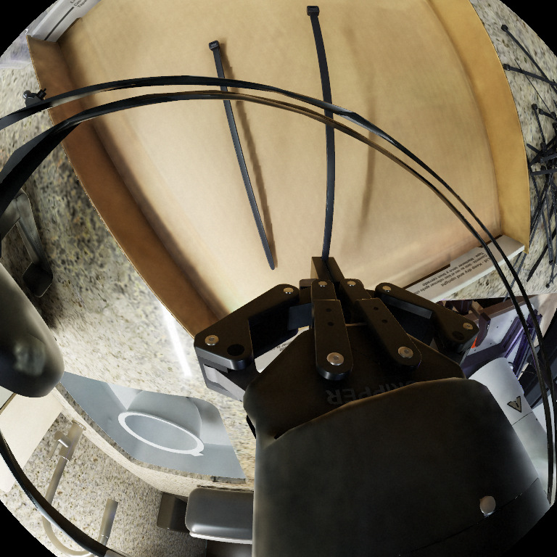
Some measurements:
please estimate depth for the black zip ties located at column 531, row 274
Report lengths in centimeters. I'd say 20.5 centimeters.
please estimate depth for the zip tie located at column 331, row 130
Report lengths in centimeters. I'd say 11.4 centimeters.
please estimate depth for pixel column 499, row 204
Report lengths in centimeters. I'd say 17.1 centimeters.
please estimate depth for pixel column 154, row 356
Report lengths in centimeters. I'd say 26.7 centimeters.
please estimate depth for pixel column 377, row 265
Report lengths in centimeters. I'd say 20.6 centimeters.
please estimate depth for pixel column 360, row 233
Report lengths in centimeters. I'd say 19.2 centimeters.
